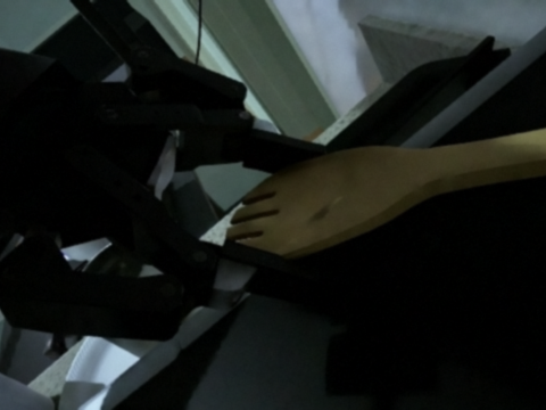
delta depth the wooden utensil at pixel (306, 189) vs the spot at (67, 316)? (in centimetres)
=> 5 cm
50 cm: is the spot at (213, 394) farther than that from the camera? Reply YES or NO.
=> NO
The spot at (363, 293) — depth? (in centimetres)
=> 18 cm
Can you see whether the spot at (108, 276) or the spot at (503, 113) is farther from the camera?
=> The spot at (503, 113)
From where the camera stands, is the spot at (377, 327) or the spot at (143, 49) closer?
=> The spot at (377, 327)
